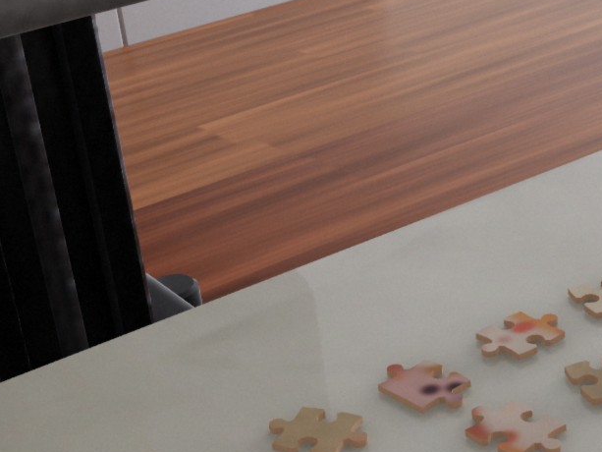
Prompt: Distance of pixel (15, 60) from the lens? Use millimetres. Spell it out.
Response: Five hundred seventy-nine millimetres.

Prompt: Camera distance of pixel (541, 436)? Use millimetres. Spell it out.
Response: Three hundred two millimetres.

Prompt: Please give distance of pixel (27, 313) from pixel (532, 336). Use millimetres. Spell it out.
Response: Three hundred fifty-two millimetres.

Prompt: Please report the distance between the lens and pixel (532, 336). Use millimetres. Spell it out.
Response: Three hundred forty-seven millimetres.

Prompt: Please report the distance between the lens and pixel (406, 378). Use millimetres. Spell it out.
Response: Three hundred thirty-four millimetres.

